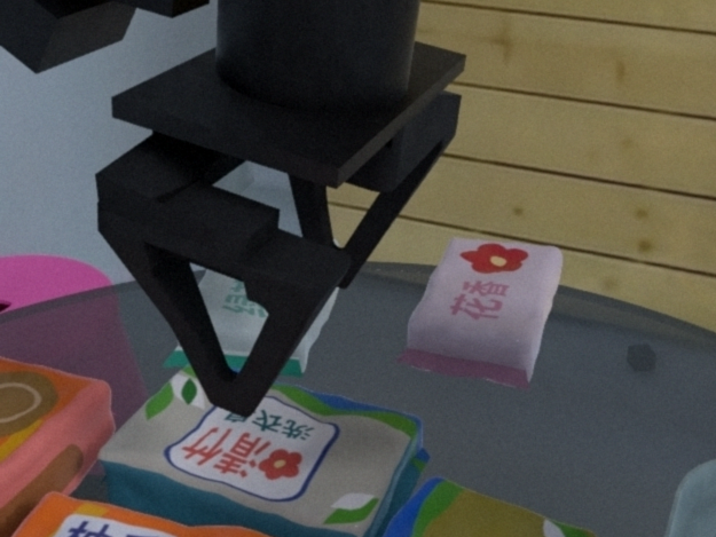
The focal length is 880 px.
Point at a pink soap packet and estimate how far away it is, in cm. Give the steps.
Location: (486, 293)
Opposite edges: (425, 290), (544, 324)
Apparent size = √((544 − 425)² + (324 − 290)²) = 124 px
Real size ≈ 6.1 cm
Depth = focal length × real size ÷ apparent size = 880 × 6.1 ÷ 124 = 43.3 cm
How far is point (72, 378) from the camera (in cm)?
35.5
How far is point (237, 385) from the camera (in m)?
0.267
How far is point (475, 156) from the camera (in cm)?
116.3
